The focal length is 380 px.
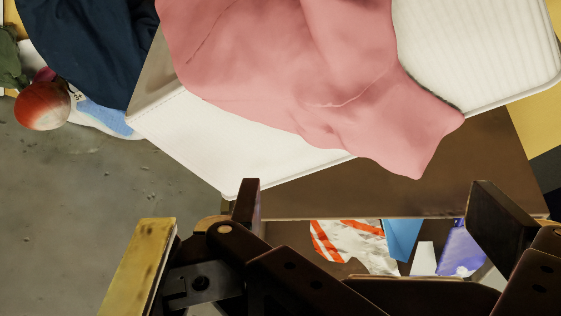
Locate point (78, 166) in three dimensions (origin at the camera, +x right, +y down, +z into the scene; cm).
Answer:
(-40.4, 1.6, 76.9)

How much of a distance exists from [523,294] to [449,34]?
0.782ft

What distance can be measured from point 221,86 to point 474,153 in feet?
1.497

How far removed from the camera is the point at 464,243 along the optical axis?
0.646 metres

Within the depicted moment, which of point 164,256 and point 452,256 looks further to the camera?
point 452,256

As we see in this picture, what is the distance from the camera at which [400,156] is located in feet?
1.029

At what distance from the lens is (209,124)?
1.229 ft

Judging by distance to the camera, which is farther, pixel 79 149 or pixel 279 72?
pixel 79 149

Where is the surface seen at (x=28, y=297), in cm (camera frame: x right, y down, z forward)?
(-41.0, 22.6, 62.7)

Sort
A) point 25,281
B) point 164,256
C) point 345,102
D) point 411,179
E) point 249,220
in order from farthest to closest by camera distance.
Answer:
point 25,281, point 411,179, point 345,102, point 249,220, point 164,256

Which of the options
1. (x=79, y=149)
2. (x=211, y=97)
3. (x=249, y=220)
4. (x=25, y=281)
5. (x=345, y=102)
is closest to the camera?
(x=249, y=220)

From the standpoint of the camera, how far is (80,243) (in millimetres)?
703

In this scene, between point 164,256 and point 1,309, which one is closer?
point 164,256

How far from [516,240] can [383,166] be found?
0.206 m

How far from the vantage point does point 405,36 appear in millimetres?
283

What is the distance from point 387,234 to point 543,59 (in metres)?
0.412

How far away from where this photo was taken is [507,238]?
13.0 centimetres

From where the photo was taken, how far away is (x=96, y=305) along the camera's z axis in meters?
0.669

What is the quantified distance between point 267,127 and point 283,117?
0.042 metres

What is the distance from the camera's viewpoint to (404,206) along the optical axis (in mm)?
564

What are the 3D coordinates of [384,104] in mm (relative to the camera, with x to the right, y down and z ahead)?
(75, -39, 280)

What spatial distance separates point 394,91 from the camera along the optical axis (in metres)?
0.283

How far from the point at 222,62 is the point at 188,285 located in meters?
0.228
